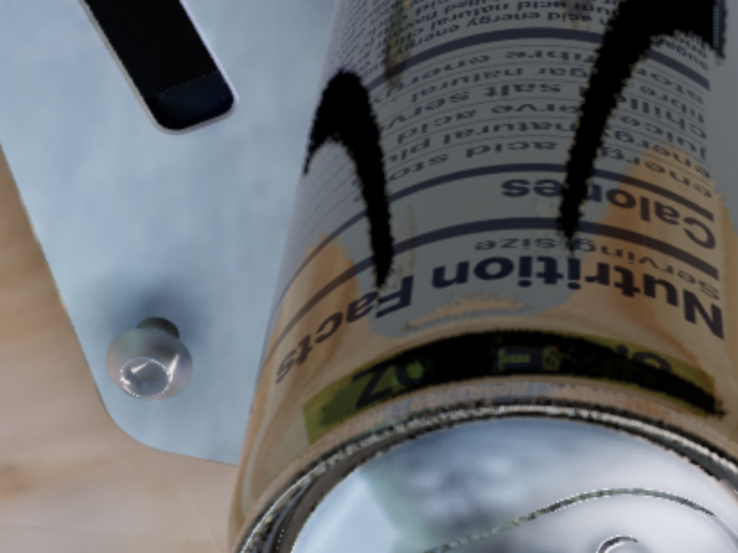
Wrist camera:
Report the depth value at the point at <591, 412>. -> Roughly 167 millimeters.
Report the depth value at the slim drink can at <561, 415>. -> Roughly 173 millimeters.
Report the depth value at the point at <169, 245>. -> Roughly 327 millimeters.
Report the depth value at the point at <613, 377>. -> Roughly 172 millimeters.
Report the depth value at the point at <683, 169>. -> Roughly 199 millimeters.
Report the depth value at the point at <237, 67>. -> Roughly 308 millimeters.
